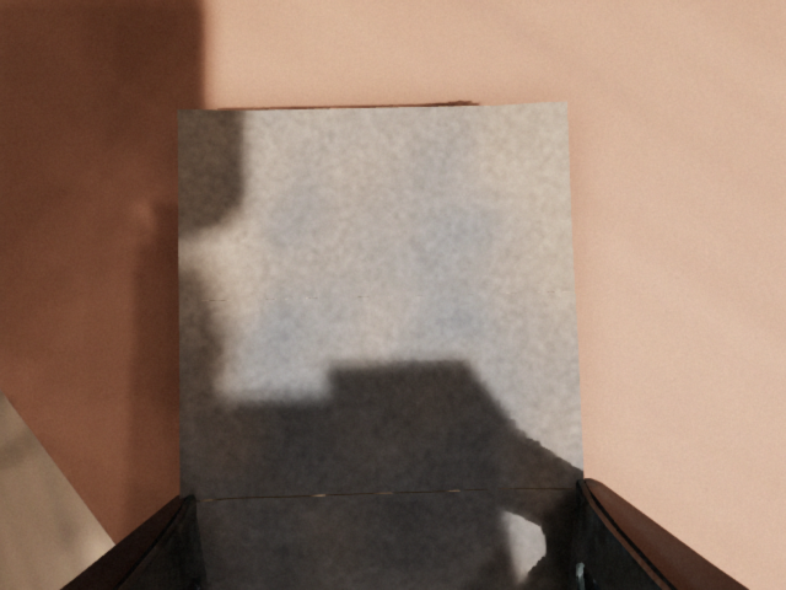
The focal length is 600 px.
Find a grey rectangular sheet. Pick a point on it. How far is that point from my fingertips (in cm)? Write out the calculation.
Where the fingertips would meet: pixel (384, 522), depth ≈ 9.5 cm
Grey rectangular sheet: pixel (441, 359), depth ≈ 9.5 cm
Forward = object depth − fingertip depth = 9.5 − 9.5 = 0.0 cm
Right of the fingertips ≈ 0.9 cm
Down from the fingertips ≈ -2.6 cm
Total distance = √(forward² + right² + down²) = √(0.0² + 0.9² + (-2.6)²) = 2.8 cm
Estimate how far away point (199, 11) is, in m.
0.116
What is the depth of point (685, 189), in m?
0.122
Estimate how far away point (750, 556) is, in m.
0.132
